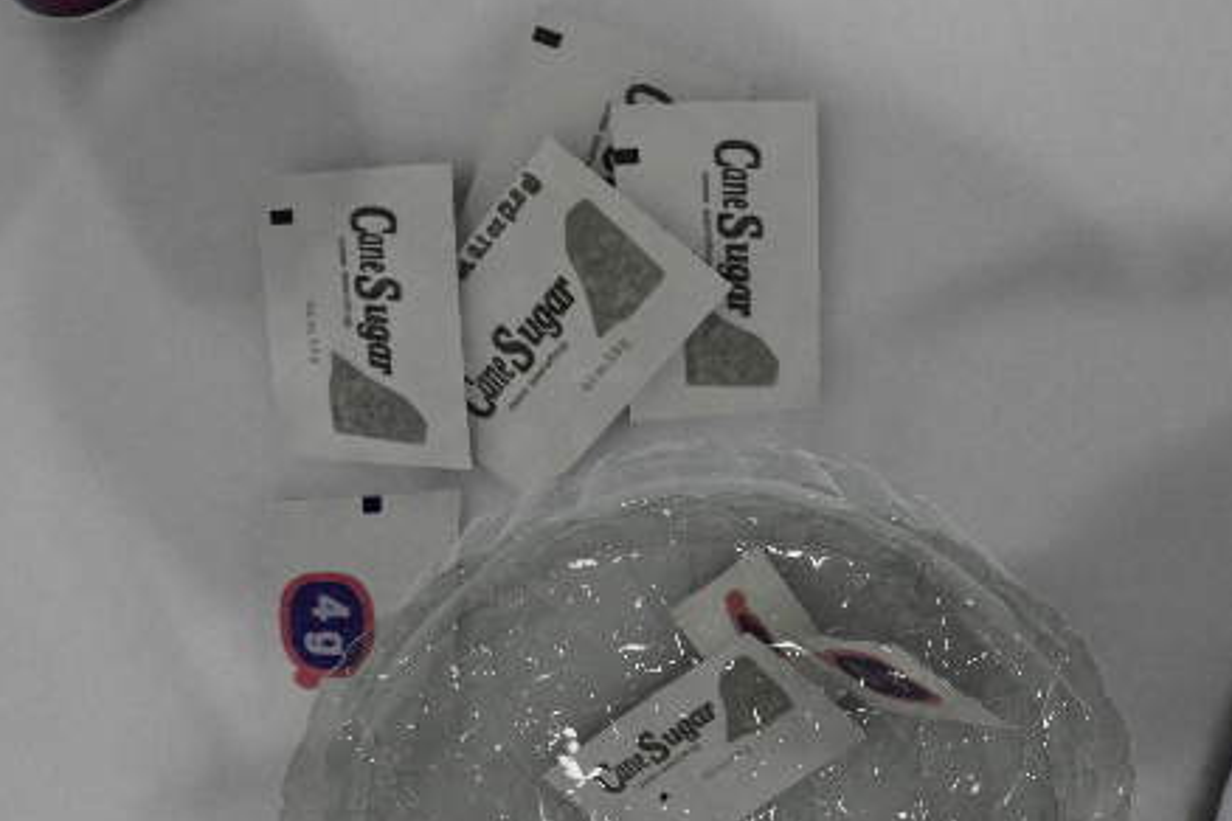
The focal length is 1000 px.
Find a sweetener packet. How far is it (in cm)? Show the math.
Location: (389, 347)
Endpoints: (353, 168), (373, 460)
Apparent span = sqrt((373 - 353)^2 + (460 - 168)^2) = 293 px
Real span ≈ 5.4 cm
Depth = focal length * real span / apparent span = 1000 * 5.4 / 293 = 18.4 cm
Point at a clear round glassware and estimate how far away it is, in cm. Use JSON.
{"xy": [639, 726], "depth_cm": 11.3}
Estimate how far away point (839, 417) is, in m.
0.184
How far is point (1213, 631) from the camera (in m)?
0.199
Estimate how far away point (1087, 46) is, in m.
0.164
